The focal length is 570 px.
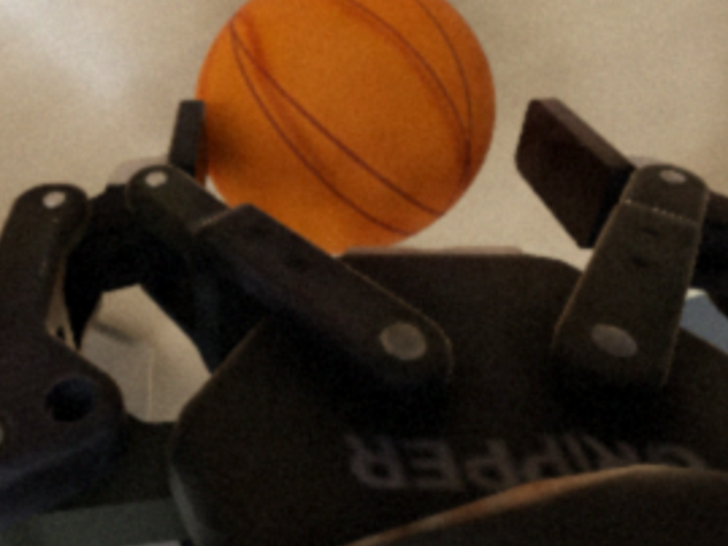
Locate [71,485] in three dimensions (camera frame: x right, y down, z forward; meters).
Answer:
(-0.035, 0.024, 0.068)

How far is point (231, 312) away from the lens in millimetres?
98

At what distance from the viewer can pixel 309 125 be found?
0.133m

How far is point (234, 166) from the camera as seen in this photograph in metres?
0.144

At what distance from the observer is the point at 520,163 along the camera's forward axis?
167mm

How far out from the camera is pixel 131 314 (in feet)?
0.894

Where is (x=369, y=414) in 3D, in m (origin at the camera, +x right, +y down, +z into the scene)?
(-0.001, 0.015, 0.076)

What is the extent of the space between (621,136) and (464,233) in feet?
0.238

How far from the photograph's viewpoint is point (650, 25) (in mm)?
219

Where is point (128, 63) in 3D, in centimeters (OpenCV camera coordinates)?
(-8.8, -7.8, 18.7)

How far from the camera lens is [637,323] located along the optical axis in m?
0.086

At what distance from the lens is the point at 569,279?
0.101m

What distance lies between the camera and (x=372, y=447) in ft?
0.240
